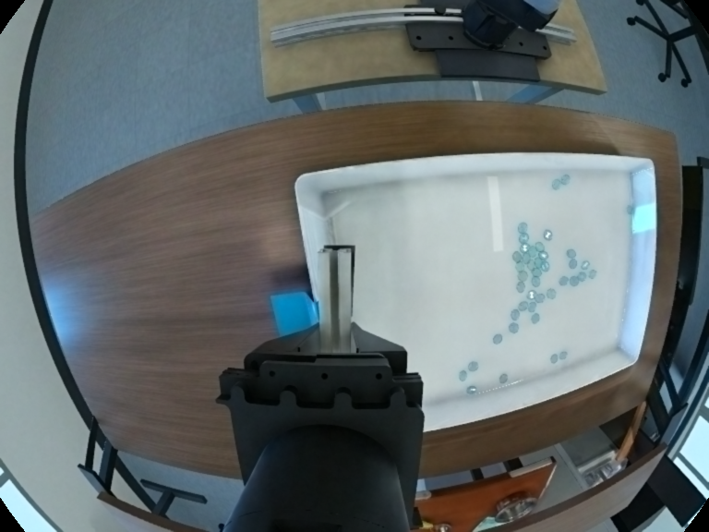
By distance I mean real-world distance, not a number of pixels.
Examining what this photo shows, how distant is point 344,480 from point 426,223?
0.213 metres

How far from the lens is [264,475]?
0.069m

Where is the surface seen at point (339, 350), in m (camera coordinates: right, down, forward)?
(-0.010, 0.056, 0.188)

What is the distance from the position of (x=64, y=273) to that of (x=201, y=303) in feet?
0.856

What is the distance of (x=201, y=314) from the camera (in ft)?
0.891

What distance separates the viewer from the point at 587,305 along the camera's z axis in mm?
257

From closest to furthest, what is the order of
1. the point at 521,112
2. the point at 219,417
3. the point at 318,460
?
1. the point at 318,460
2. the point at 521,112
3. the point at 219,417

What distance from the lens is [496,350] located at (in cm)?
26.9

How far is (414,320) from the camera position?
264 mm

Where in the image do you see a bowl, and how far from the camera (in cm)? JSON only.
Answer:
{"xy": [513, 508], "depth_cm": 42.9}

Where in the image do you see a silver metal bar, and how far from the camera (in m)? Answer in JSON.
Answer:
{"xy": [330, 303], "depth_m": 0.176}

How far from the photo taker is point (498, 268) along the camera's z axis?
0.823ft

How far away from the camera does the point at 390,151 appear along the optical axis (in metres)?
0.234

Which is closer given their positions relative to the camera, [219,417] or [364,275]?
[364,275]

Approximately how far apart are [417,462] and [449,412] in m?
0.202

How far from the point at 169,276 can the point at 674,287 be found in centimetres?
68.5

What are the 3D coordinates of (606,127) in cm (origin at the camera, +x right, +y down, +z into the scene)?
(28.3, -15.5, 21.5)

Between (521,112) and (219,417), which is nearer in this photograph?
(521,112)

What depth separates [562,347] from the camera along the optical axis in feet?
0.880
